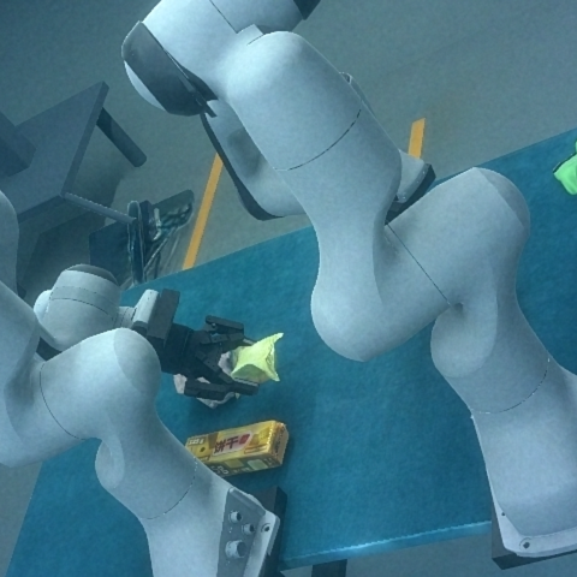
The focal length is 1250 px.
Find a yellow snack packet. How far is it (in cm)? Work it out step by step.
Pixel: (249, 441)
Endpoints: (234, 427), (243, 472)
Size in pixels = √((243 − 234)² + (472 − 427)²) = 46 px
True size ≈ 6.7 cm
Distance from the camera = focal length × true size ÷ size in pixels = 1250 × 6.7 ÷ 46 = 182.1 cm
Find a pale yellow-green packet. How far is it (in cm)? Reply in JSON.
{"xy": [263, 361], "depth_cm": 179.4}
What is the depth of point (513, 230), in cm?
127.1
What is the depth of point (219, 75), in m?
1.204
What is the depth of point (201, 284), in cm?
226.2
